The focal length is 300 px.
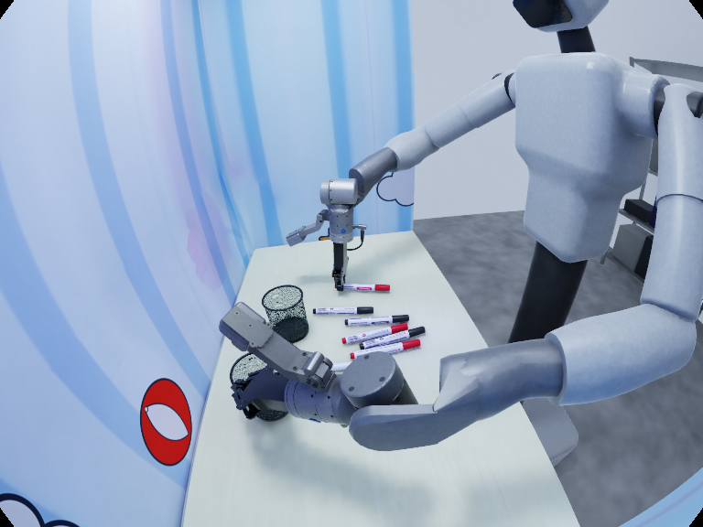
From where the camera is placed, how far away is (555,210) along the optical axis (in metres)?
0.447

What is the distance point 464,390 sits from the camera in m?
0.215

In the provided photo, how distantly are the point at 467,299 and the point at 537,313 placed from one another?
1.322 meters

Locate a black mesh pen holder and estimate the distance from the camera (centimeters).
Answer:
(292, 323), 68.8 centimeters

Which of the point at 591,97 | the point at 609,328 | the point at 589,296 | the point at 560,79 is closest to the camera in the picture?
the point at 609,328

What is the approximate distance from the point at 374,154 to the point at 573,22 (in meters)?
0.524

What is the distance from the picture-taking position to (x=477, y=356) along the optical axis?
239 mm

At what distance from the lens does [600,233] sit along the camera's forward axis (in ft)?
1.344

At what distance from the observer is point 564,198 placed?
1.363 ft

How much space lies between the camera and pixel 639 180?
320 mm

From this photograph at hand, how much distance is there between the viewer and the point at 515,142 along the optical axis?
0.503 m

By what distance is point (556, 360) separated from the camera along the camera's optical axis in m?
0.210

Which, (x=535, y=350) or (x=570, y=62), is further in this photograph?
(x=570, y=62)

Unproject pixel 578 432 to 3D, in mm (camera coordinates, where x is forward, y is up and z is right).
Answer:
(898, -765, 1030)

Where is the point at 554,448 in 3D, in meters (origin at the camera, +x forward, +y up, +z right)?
(0.693, -0.629, 0.688)

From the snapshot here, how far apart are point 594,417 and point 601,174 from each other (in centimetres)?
131.8

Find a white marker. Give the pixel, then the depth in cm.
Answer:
(361, 337), 61.2 cm

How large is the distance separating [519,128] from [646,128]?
0.888ft

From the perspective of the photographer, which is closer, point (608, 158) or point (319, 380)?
point (319, 380)
